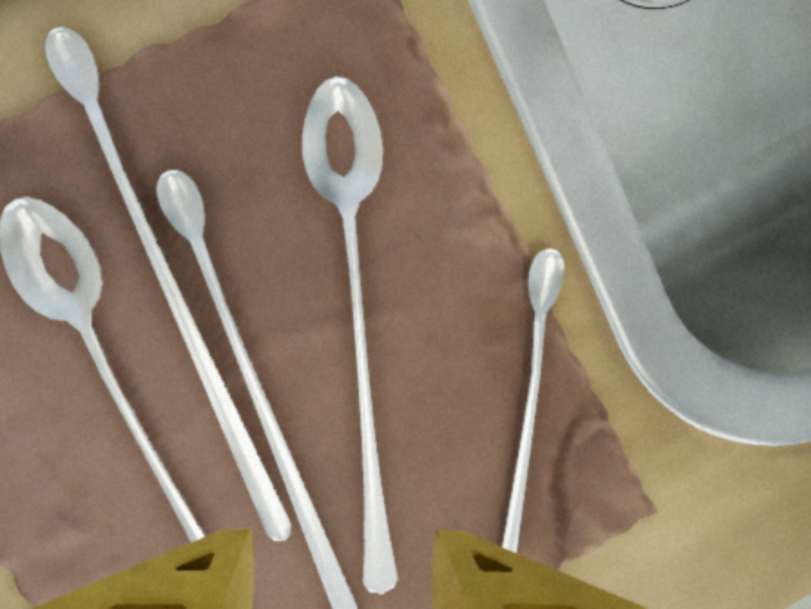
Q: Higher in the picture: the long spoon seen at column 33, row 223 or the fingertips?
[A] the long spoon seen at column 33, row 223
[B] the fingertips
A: A
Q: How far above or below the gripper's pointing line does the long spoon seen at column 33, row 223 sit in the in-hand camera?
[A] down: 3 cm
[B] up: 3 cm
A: B
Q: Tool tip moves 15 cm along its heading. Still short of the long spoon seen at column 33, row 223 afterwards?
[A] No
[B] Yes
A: A
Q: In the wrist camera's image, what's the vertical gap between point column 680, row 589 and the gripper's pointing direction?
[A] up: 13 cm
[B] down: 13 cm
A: B
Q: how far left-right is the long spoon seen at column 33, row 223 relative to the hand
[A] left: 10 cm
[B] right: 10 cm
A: A
